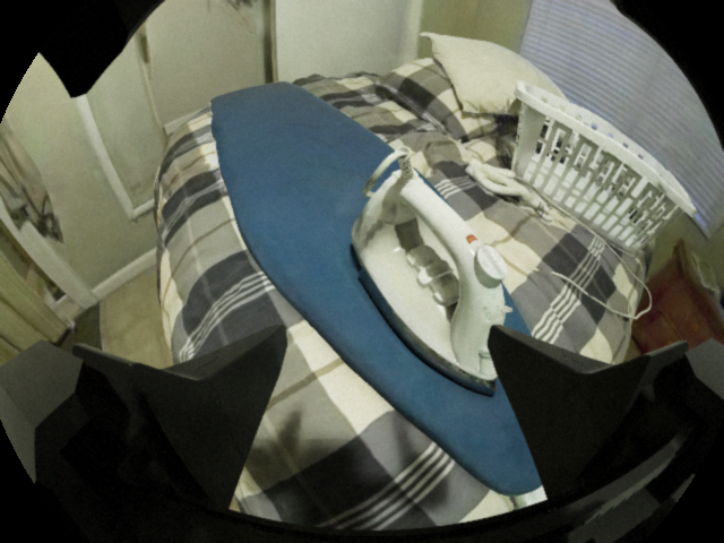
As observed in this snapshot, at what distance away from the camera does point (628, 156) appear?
32.0cm

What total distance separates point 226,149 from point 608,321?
835mm

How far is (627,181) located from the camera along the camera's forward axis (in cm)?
90.3

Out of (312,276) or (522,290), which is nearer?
(312,276)

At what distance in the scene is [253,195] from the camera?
411 mm

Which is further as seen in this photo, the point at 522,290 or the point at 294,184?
the point at 294,184

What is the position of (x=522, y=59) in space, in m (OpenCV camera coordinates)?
(0.595, -0.789, 0.654)

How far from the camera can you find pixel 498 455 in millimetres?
210

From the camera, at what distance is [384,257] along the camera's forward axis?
0.983 feet

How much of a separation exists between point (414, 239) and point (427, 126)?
57.5 cm

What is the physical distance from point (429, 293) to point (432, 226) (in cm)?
7.3

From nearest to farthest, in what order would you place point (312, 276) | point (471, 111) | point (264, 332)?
1. point (264, 332)
2. point (312, 276)
3. point (471, 111)

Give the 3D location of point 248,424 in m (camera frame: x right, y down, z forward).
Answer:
(-0.036, 0.049, 0.071)

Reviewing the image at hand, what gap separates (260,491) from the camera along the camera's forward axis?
230 millimetres

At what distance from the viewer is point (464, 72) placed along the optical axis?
2.116 ft

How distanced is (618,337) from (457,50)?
974mm

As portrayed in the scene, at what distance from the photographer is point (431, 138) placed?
579 mm
